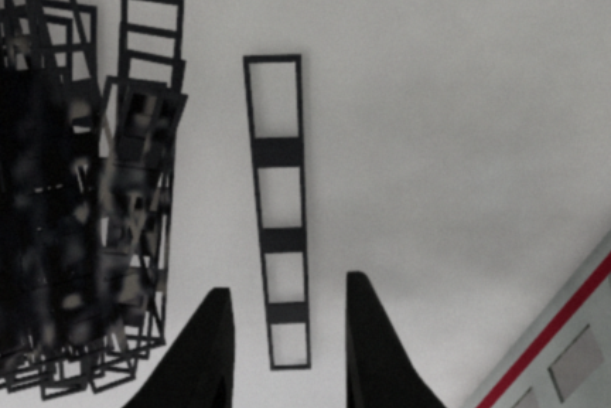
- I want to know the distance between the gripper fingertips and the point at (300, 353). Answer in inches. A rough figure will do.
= 2
